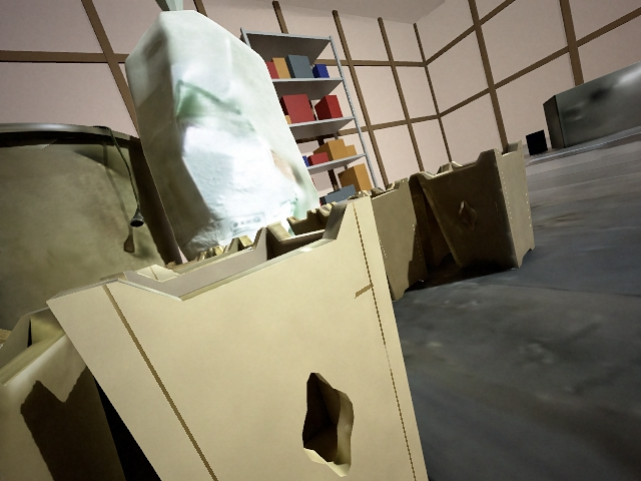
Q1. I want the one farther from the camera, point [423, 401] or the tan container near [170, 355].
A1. Point [423, 401] is further.

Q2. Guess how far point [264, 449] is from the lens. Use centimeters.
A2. Roughly 7.0 cm from the viewpoint.

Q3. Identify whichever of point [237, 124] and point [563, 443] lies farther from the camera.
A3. Point [237, 124], by depth.

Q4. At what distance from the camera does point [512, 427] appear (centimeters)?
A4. Somewhere near 13.2 cm.

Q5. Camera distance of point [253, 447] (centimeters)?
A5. It's roughly 6.9 cm from the lens.

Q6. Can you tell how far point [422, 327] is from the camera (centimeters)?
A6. Close to 24.2 cm.

